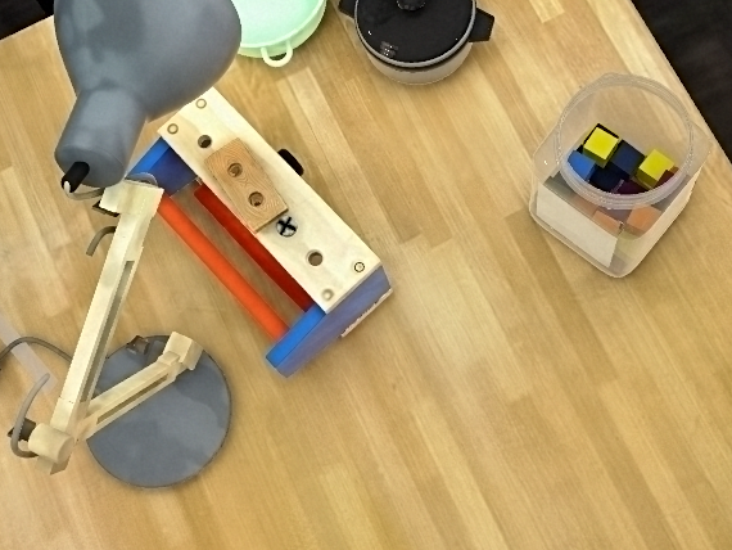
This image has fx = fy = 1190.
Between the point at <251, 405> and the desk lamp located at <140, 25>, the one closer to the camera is the desk lamp located at <140, 25>.
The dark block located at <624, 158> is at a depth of 1.154 meters.
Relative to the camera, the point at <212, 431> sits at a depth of 1.179 meters.
